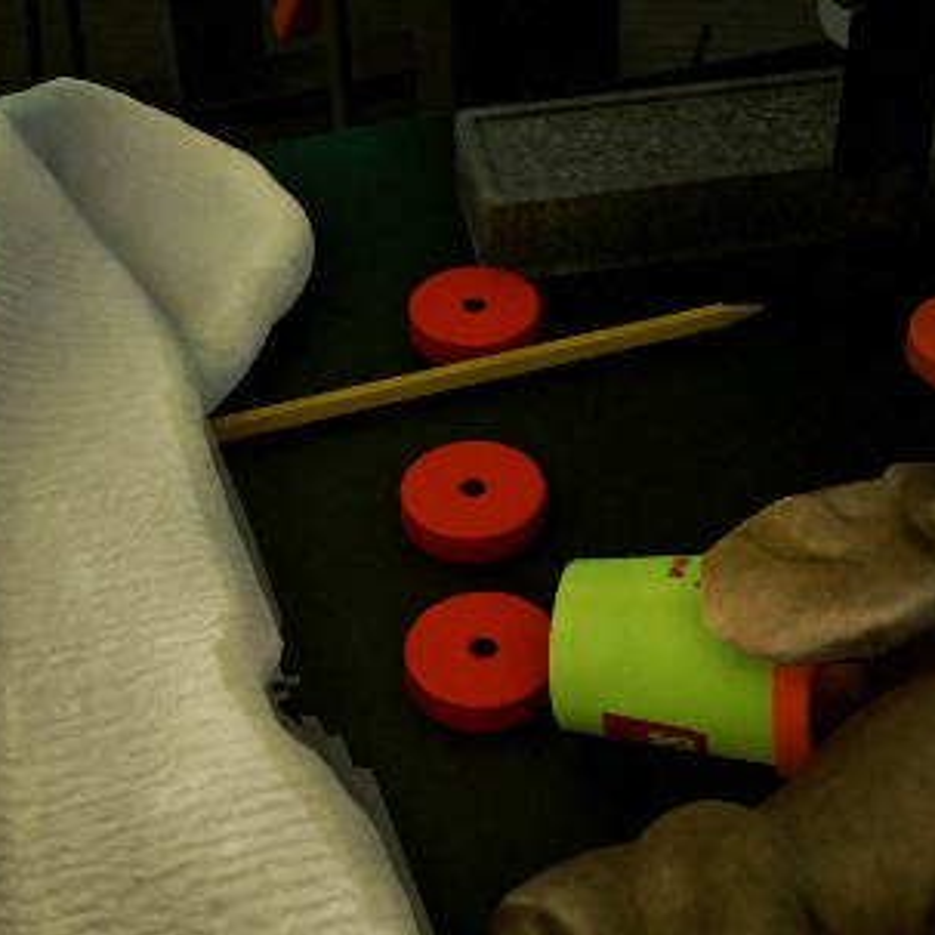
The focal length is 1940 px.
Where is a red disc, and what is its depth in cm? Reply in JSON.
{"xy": [486, 303], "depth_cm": 52.7}
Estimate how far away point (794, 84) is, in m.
0.573
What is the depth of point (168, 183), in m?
0.546
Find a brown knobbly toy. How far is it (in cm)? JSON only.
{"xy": [924, 757], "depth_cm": 35.4}
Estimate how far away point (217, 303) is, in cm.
50.7
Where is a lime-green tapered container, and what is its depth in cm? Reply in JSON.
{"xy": [646, 612], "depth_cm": 40.3}
